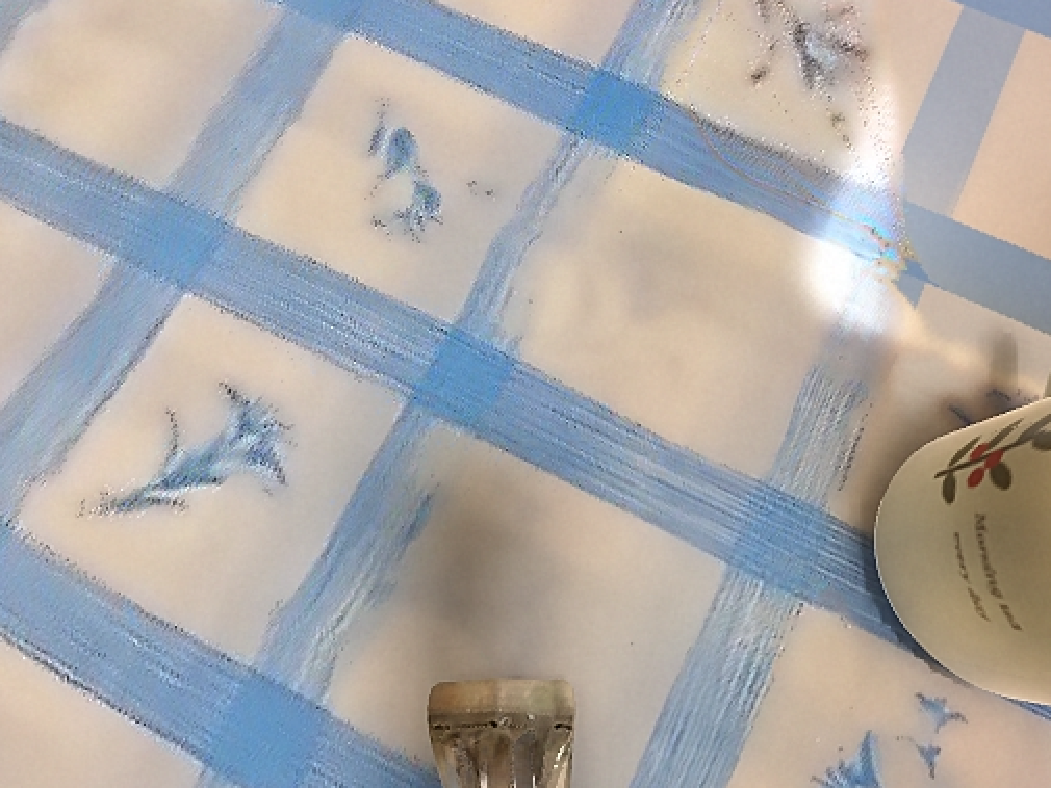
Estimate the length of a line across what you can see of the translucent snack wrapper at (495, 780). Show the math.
Real size ~ 3.4 cm
Endpoints: (441, 780), (569, 780)
Size in the image = 569 - 441 = 128 px
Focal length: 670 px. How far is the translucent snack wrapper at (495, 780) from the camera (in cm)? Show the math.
Depth = focal length * real size / size in the image = 670 * 3.4 / 128 = 17.8 cm
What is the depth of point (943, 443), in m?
0.187
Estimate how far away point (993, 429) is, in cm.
16.7
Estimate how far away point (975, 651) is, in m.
0.167
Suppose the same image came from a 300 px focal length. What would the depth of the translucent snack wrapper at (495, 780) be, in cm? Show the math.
Depth = focal length * real size / size in the image = 300 * 3.4 / 128 = 8.0 cm
